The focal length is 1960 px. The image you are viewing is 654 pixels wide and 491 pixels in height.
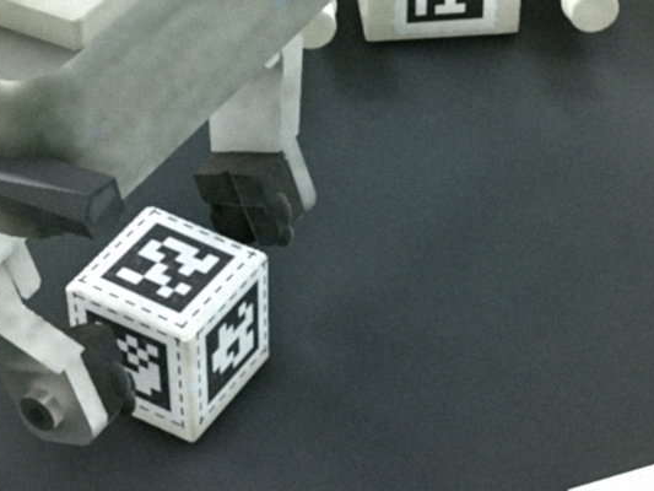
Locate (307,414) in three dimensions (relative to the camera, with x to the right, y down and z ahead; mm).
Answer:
(-4, 35, 404)

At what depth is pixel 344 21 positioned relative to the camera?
0.507 meters

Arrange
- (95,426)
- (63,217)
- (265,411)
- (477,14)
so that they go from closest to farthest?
1. (63,217)
2. (95,426)
3. (265,411)
4. (477,14)

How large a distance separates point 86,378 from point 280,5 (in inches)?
3.41

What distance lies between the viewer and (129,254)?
39.4cm

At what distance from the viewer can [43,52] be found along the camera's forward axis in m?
0.273

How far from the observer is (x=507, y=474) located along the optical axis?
39.2 centimetres

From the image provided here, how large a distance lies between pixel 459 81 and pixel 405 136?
0.086 feet

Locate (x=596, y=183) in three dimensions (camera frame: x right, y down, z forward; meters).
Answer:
(0.063, -0.015, 0.459)

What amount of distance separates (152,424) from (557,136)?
13.2 cm

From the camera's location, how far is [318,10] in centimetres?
32.0

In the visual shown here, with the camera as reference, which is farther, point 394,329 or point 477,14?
point 477,14

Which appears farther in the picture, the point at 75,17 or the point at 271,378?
the point at 271,378

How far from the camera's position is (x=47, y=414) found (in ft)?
1.173

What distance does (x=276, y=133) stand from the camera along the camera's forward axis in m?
0.400

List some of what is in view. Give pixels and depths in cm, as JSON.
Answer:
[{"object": "white marker cube", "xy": [187, 350], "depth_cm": 37.9}]

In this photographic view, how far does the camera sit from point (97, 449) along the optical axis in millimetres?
396

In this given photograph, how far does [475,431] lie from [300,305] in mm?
52
